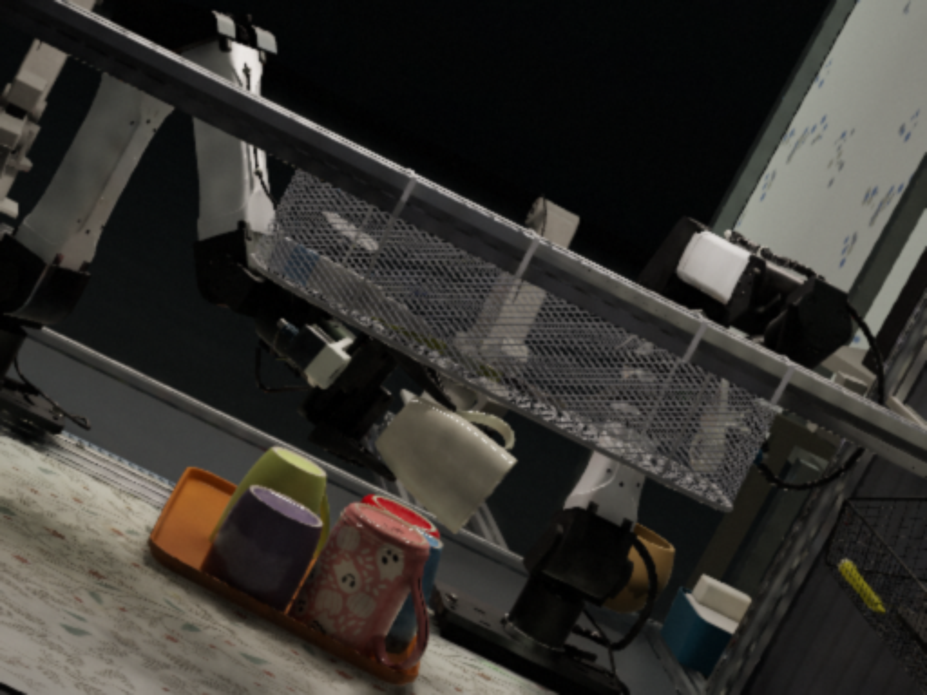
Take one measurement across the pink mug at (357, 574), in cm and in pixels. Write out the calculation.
Actual size ≈ 11.0 cm
Opposite edges: (318, 554), (427, 610)
Size in pixels = √((427 − 318)² + (610 − 554)²) = 123 px
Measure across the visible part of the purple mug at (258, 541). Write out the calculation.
Actual size ≈ 8.5 cm
Opposite edges: (222, 523), (308, 566)
Size in pixels = √((308 − 222)² + (566 − 523)²) = 96 px
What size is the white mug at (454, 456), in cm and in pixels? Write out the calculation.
Actual size ≈ 10.4 cm
Opposite edges: (402, 410), (493, 490)
Size in pixels = √((493 − 402)² + (490 − 410)²) = 121 px
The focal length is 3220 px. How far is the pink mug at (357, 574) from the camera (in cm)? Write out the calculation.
Distance = focal length × actual size / size in pixels = 3220 × 11.0 / 123 = 288.0 cm
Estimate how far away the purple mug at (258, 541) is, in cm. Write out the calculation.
Distance = focal length × actual size / size in pixels = 3220 × 8.5 / 96 = 285.1 cm
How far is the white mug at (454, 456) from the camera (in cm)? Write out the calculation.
Distance = focal length × actual size / size in pixels = 3220 × 10.4 / 121 = 276.8 cm
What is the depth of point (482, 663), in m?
3.11
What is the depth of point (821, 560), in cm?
342.8
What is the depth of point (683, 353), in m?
2.31
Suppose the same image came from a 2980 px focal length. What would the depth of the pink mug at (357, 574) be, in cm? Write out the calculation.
Distance = focal length × actual size / size in pixels = 2980 × 11.0 / 123 = 266.5 cm
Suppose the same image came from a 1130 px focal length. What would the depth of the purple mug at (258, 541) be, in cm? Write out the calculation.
Distance = focal length × actual size / size in pixels = 1130 × 8.5 / 96 = 100.1 cm
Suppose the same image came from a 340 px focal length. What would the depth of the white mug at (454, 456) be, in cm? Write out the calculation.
Distance = focal length × actual size / size in pixels = 340 × 10.4 / 121 = 29.2 cm
